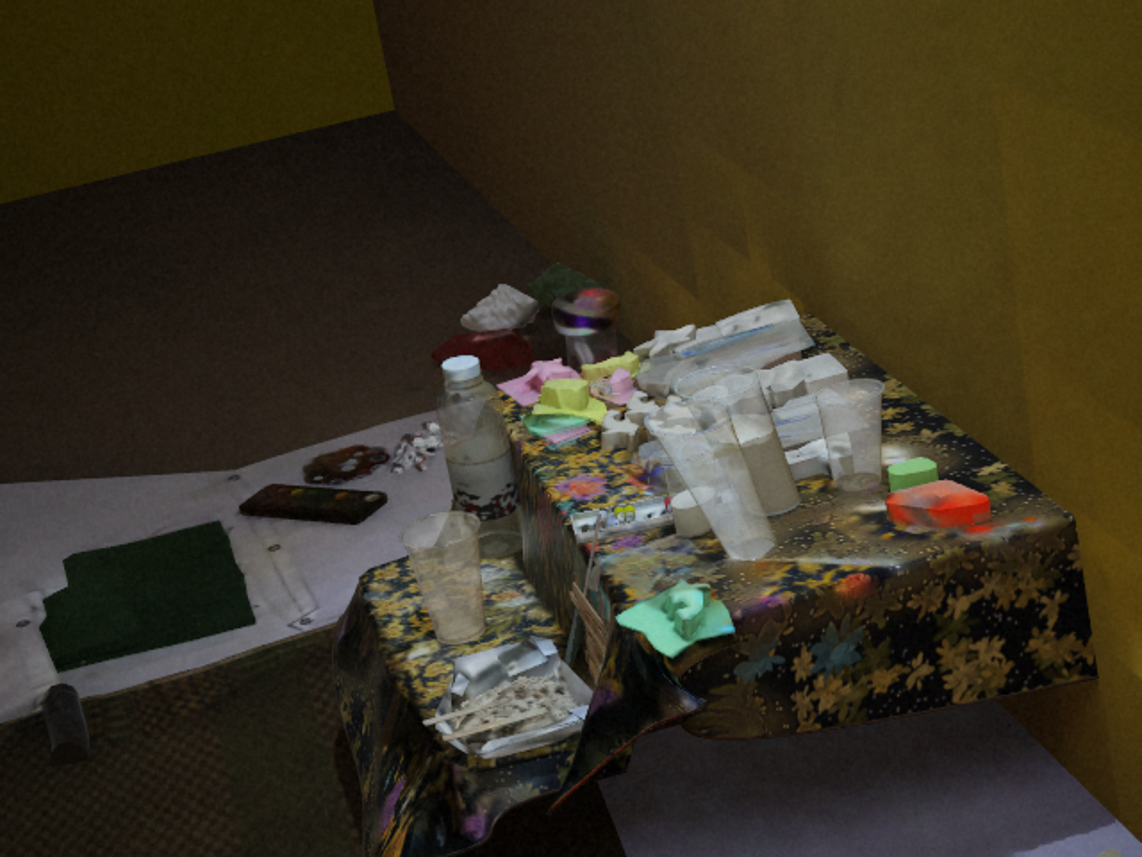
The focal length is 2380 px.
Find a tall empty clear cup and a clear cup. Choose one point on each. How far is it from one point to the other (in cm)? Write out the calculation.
Tall empty clear cup: at (712, 474), depth ≈ 214.6 cm
Clear cup: at (839, 418), depth ≈ 223.8 cm
Difference across the image ≈ 13.4 cm
Depth difference = 223.8 - 214.6 = 9.2 cm
Distance = √(difference across the image² + depth difference²) = √(13.4² + 9.2²) = 16.3 cm
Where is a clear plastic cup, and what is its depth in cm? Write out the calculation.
Location: (446, 582)
Opposite edges: (438, 512), (445, 642)
Span in pixels = √((445 - 438)² + (642 - 512)²) = 130 px
Real span ≈ 13.1 cm
Depth = focal length × real span / span in pixels = 2380 × 13.1 / 130 = 239.8 cm
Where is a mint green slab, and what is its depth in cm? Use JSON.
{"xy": [671, 620], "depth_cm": 208.4}
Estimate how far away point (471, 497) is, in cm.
252.2
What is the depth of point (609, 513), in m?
2.31
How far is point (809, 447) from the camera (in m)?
2.33
